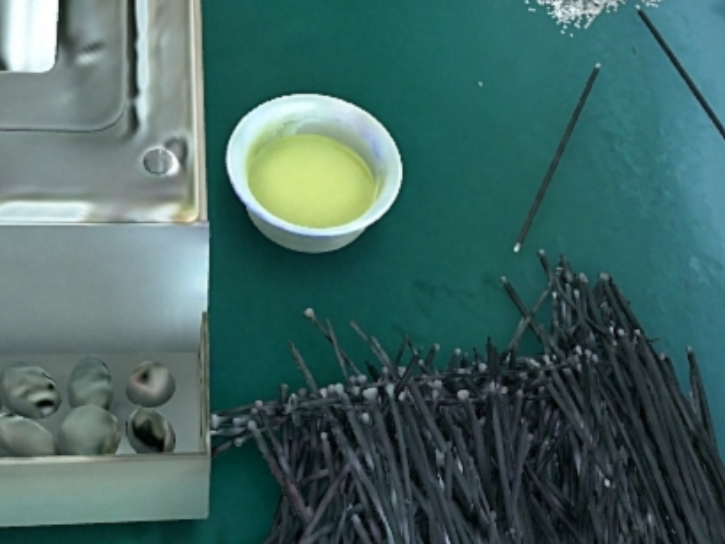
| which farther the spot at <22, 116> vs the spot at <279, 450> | spot at <279, 450> |
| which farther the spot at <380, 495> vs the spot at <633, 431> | spot at <633, 431> |
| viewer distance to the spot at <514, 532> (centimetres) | 27 |
